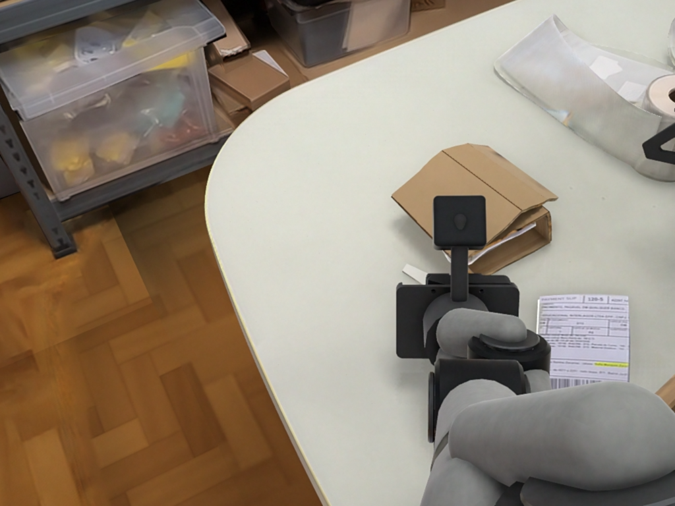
Q1. Checking: how far is the spot at column 465, row 367 from my camera right now? Use a full sentence.
A1. The spot at column 465, row 367 sits 494 mm from the camera.

Q2. If I'm looking through this camera, how far away is the spot at column 472, row 414? Use a full sentence.
A2. By my estimate, the spot at column 472, row 414 is 285 mm from the camera.

Q3. Estimate the camera's range to the spot at column 583, row 470. Use a full sentence.
A3. By my estimate, the spot at column 583, row 470 is 213 mm from the camera.

Q4. How far into the scene is the spot at column 478, row 156, counting from the camera? Use a full sentence.
A4. The estimated depth of the spot at column 478, row 156 from the camera is 785 mm.

Q5. From the camera's point of view, how much farther is the spot at column 573, row 130 than the spot at column 530, row 338? Use a full sentence.
A5. Taking the spot at column 530, row 338 as the reference, the spot at column 573, row 130 is farther away by 342 mm.

Q6. camera to the spot at column 620, row 99 distance pls
Use a full sentence.
A6. In this image, the depth of the spot at column 620, row 99 is roughly 796 mm.

